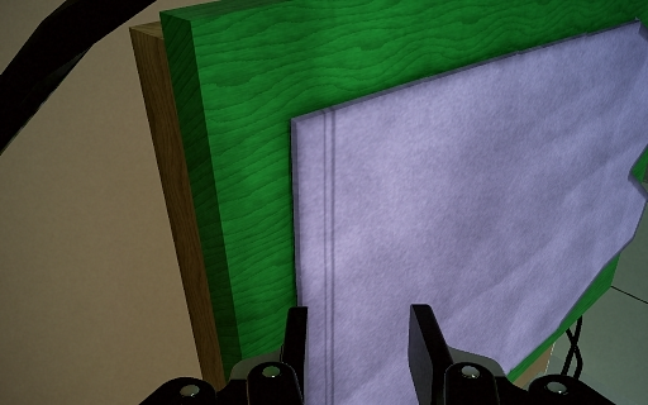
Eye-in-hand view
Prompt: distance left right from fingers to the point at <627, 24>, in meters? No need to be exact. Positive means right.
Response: 0.19

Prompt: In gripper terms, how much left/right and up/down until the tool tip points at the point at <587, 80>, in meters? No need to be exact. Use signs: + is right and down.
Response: (0.16, -0.07)

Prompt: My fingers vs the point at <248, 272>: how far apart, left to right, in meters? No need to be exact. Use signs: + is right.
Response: -0.04

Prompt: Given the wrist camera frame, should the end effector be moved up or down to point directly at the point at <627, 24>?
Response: up

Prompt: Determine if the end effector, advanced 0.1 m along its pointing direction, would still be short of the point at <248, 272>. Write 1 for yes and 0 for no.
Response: 0

